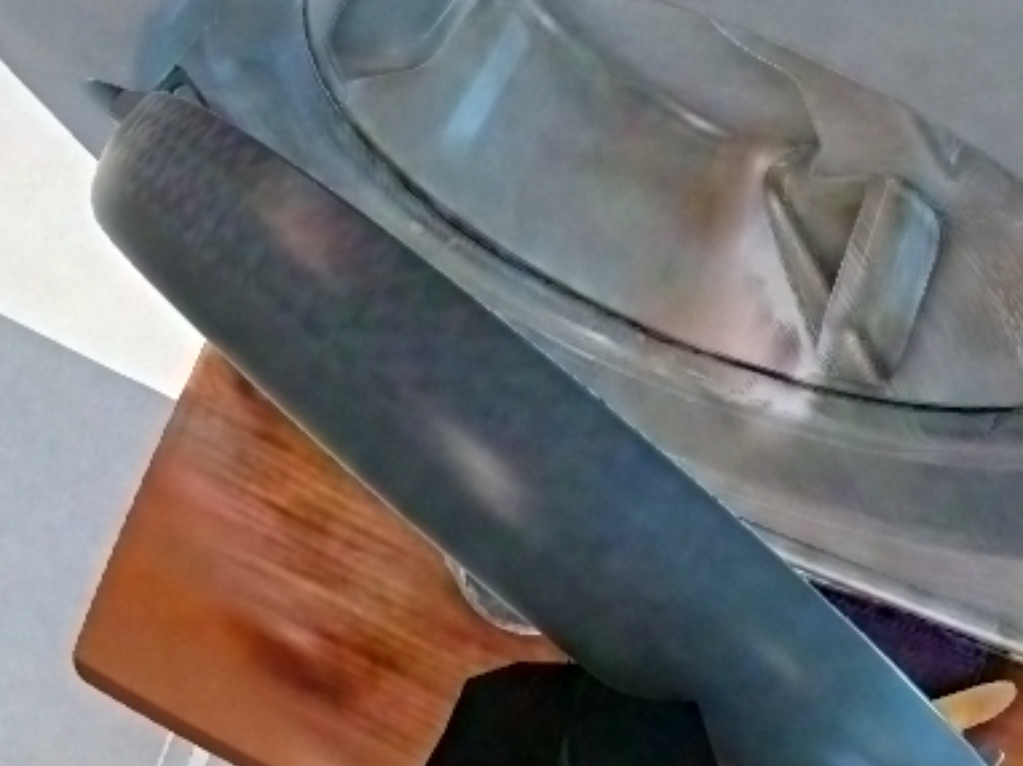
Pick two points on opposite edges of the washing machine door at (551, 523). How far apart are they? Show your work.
Actual span ≈ 2.6 cm
Edges: (493, 594), (634, 426)
Span in pixels = √((634 - 493)² + (594 - 426)²) = 219 px
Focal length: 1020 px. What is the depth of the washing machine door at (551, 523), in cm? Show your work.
Distance = focal length × actual span / span in pixels = 1020 × 2.6 / 219 = 12.1 cm
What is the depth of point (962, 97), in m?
0.108
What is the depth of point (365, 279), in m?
0.117
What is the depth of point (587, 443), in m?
0.115
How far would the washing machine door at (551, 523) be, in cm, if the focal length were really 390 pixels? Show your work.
Distance = focal length × actual span / span in pixels = 390 × 2.6 / 219 = 4.6 cm
